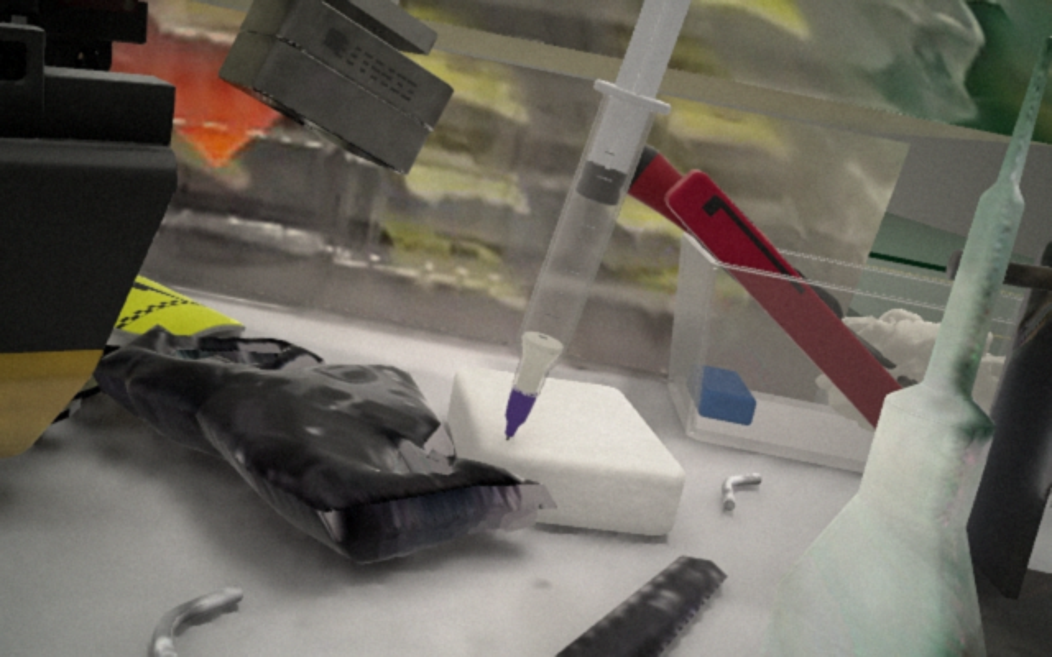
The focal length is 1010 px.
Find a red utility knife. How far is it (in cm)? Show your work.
Position in the image: (712, 217)
Edges: (714, 256), (750, 222)
Span in the image = sqrt((750 - 714)^2 + (256 - 222)^2) = 50 px
Actual span ≈ 1.4 cm
Depth = focal length * actual span / span in the image = 1010 * 1.4 / 50 = 28.3 cm
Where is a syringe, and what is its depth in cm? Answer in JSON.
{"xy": [536, 340], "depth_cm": 20.9}
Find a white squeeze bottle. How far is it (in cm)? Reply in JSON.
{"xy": [921, 500], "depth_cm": 12.8}
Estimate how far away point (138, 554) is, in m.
0.18
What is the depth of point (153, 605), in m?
0.16
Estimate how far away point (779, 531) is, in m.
0.25
